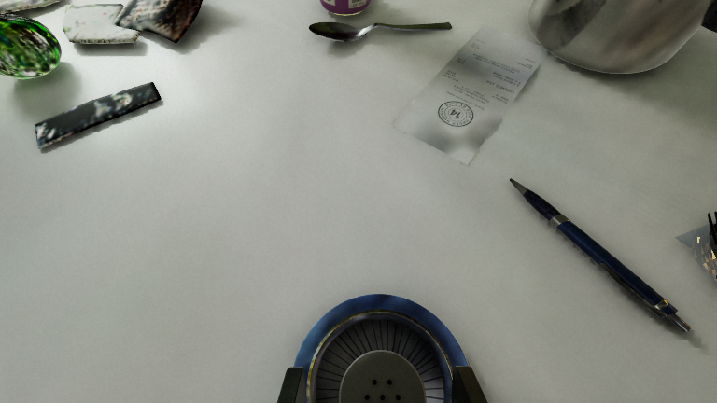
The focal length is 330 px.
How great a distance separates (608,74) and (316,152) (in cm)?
31.2

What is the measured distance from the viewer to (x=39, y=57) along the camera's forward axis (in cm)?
32.0

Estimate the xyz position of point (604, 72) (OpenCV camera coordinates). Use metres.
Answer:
(0.250, -0.131, 0.334)

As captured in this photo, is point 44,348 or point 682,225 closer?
point 44,348

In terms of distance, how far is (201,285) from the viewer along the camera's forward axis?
23.0 cm

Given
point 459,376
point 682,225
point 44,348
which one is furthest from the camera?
point 682,225

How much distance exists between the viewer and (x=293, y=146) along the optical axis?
0.293m

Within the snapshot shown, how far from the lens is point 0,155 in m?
0.291

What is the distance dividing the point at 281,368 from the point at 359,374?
0.339 ft

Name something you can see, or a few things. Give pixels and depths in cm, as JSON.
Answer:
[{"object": "till receipt", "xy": [476, 104], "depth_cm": 31.7}, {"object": "silver spoon", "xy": [340, 34], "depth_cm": 37.3}, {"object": "black flat strip", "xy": [133, 95], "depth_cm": 32.2}, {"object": "blue ring", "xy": [425, 319], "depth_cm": 18.6}, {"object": "blue pen", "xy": [547, 210], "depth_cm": 24.7}]

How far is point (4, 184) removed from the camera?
0.275m

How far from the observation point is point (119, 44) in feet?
1.218

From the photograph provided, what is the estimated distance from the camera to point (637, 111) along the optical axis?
31.2cm

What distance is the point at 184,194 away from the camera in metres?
0.269

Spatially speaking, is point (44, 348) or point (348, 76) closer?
point (44, 348)

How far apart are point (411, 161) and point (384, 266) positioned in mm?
98

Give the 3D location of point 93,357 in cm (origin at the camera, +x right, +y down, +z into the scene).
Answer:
(-16.7, 9.9, 20.8)

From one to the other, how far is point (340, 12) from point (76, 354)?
1.308 ft
